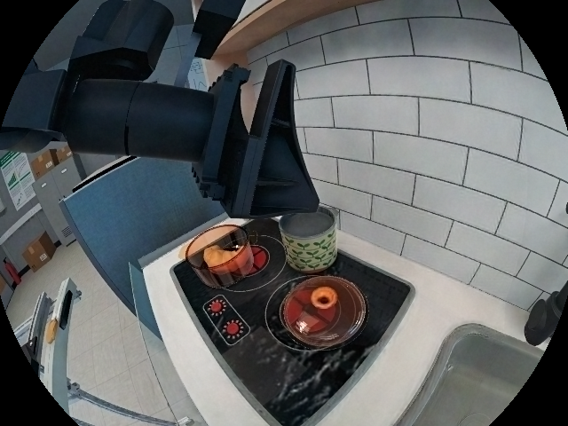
From the lens, point (353, 343) is about 15 cm away.
The clear cooking pot located at (222, 233) has a depth from the camera of 28 cm.
Measured from the camera, the farther of the clear pot lid located at (326, 303) and point (256, 275) is point (256, 275).
Point (421, 325) lies at roughly 14 cm from the camera.
